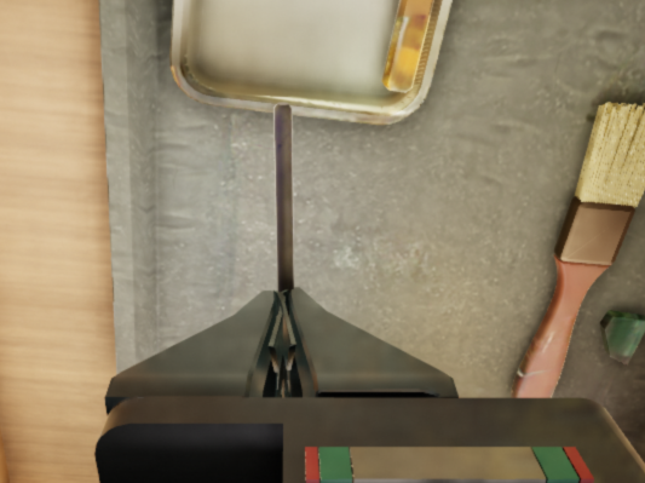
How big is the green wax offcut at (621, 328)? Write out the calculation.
Actual size: about 2.3 cm
Edges: (608, 354), (629, 313)
Size in pixels = sqrt((629 - 608)^2 + (354 - 313)^2) = 46 px
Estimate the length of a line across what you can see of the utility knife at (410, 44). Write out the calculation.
Actual size: about 1.1 cm
Edges: (391, 39), (422, 47)
Size in pixels = sqrt((422 - 391)^2 + (47 - 39)^2) = 32 px
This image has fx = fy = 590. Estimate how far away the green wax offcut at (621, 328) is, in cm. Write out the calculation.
Distance from the camera = focal length * actual size / size in pixels = 590 * 2.3 / 46 = 29.5 cm
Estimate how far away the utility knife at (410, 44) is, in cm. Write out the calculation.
Distance from the camera = focal length * actual size / size in pixels = 590 * 1.1 / 32 = 20.3 cm
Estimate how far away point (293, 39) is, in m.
0.217
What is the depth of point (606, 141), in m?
0.231
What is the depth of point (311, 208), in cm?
25.2
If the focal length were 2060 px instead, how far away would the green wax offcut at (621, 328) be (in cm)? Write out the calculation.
Distance from the camera = focal length * actual size / size in pixels = 2060 * 2.3 / 46 = 103.0 cm
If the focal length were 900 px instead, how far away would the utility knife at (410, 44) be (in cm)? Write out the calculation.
Distance from the camera = focal length * actual size / size in pixels = 900 * 1.1 / 32 = 30.9 cm
